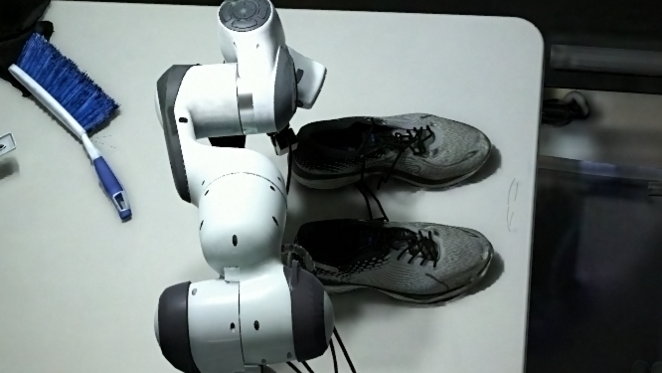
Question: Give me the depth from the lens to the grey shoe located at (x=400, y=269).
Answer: 4.28m.

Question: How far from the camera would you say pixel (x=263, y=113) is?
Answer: 3.97m.

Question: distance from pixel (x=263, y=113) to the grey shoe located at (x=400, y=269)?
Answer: 0.42m.

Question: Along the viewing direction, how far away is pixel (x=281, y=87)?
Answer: 3.97m.

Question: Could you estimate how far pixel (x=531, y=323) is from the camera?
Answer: 4.95m.

